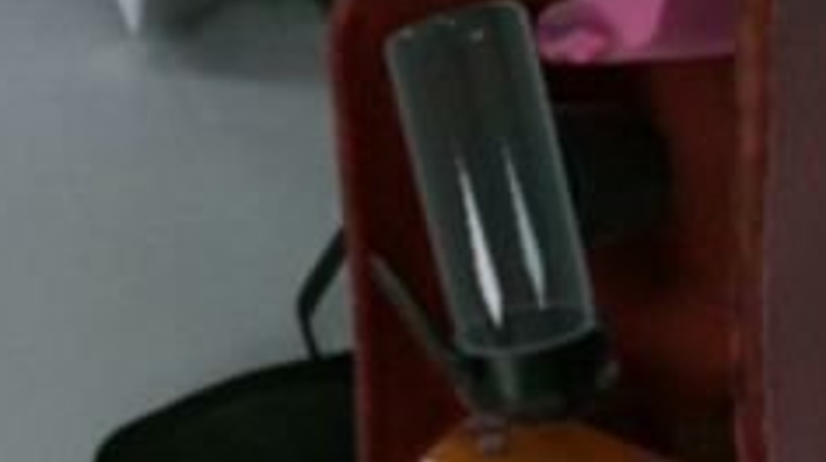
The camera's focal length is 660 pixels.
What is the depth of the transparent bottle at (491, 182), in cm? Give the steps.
Actual span: about 16.7 cm
Opposite edges: (450, 10), (532, 349)
Apparent span = sqrt((532 - 450)^2 + (349 - 10)^2) = 349 px
Depth = focal length * actual span / apparent span = 660 * 16.7 / 349 = 31.6 cm
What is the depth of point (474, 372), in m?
0.33
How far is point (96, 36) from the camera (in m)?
1.80
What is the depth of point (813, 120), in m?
0.22
